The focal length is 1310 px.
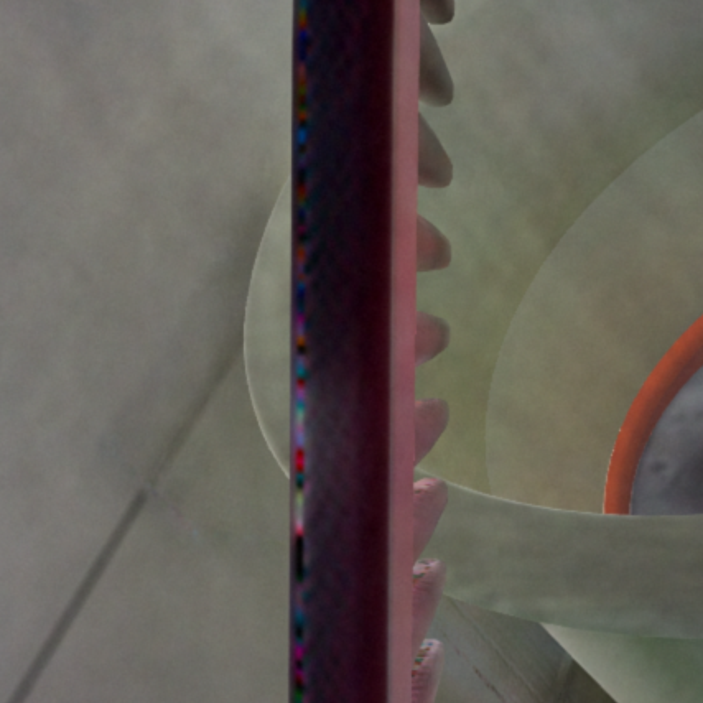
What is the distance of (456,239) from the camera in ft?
1.10

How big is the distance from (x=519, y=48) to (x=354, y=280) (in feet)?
0.91

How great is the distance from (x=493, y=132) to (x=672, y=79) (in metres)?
0.06

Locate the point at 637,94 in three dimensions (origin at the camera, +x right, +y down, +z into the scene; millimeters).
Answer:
(78, -70, 360)

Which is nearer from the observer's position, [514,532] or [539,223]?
[514,532]

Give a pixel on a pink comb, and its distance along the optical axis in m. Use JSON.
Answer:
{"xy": [364, 665], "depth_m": 0.083}

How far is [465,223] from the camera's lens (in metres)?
0.34

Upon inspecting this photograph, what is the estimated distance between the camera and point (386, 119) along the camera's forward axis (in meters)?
0.08

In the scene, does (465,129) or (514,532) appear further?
(465,129)

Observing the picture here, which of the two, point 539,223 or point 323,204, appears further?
point 539,223

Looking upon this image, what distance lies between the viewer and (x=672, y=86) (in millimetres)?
362

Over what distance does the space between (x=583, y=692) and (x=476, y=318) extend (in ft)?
0.41

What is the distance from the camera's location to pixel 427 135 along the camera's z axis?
0.364 feet

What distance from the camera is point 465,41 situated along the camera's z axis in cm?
33.5

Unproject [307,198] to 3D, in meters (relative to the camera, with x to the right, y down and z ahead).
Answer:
(-0.003, -0.009, 0.081)

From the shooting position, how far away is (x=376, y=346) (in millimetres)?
81

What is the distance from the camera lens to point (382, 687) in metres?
0.08

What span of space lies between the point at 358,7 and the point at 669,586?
11.8 centimetres
